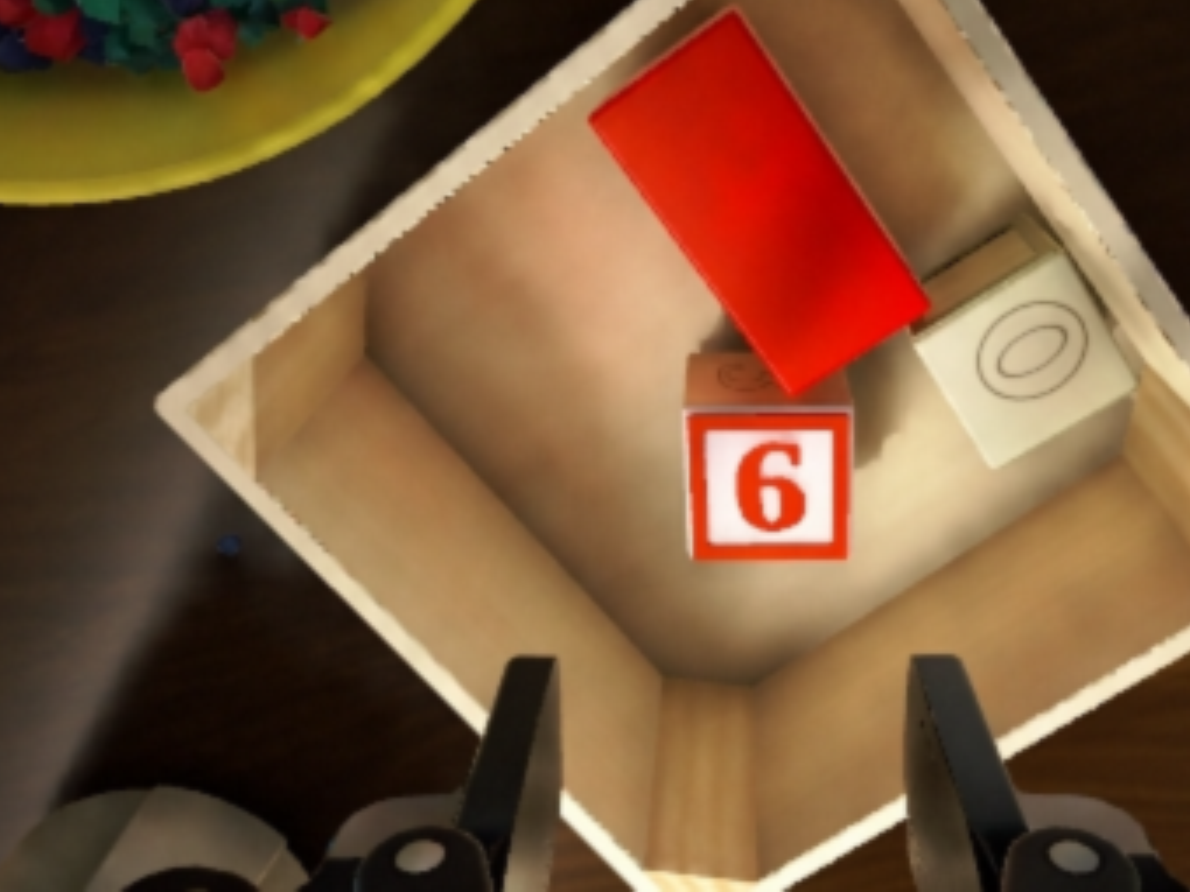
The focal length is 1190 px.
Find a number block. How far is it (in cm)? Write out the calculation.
Location: (733, 421)
Opposite edges: (682, 456), (854, 456)
Size in pixels = 854 - 682 = 172 px
Real size: about 3.0 cm
Depth = focal length * real size / size in pixels = 1190 * 3.0 / 172 = 20.8 cm
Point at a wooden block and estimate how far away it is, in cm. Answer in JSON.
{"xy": [978, 330], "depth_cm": 20.3}
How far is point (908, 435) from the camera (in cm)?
24.1
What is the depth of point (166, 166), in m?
0.164
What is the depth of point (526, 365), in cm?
23.8
